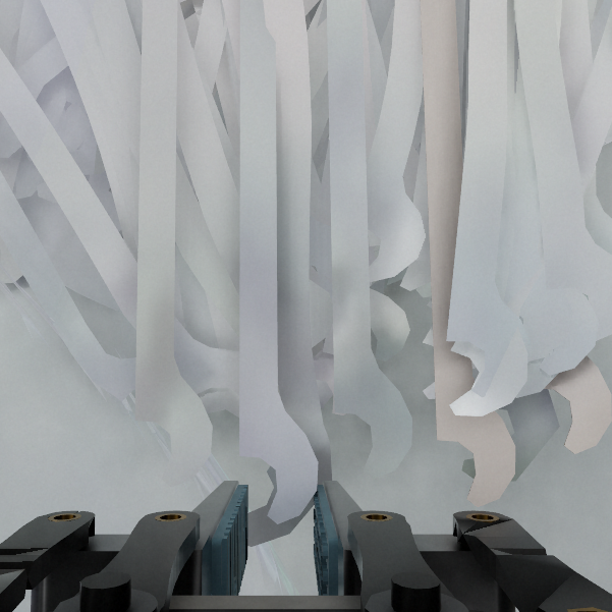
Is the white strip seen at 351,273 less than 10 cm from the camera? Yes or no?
No.

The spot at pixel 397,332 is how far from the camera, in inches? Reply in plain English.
The spot at pixel 397,332 appears at a camera distance of 8.1 in.

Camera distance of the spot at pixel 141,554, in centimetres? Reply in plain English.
Measured from the camera, the spot at pixel 141,554 is 8.5 cm away.

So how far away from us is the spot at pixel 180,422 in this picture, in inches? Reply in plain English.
The spot at pixel 180,422 appears at a camera distance of 6.7 in.

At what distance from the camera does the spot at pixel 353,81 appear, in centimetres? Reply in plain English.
Looking through the camera, the spot at pixel 353,81 is about 18.8 cm away.

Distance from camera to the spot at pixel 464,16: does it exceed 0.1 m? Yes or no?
Yes.

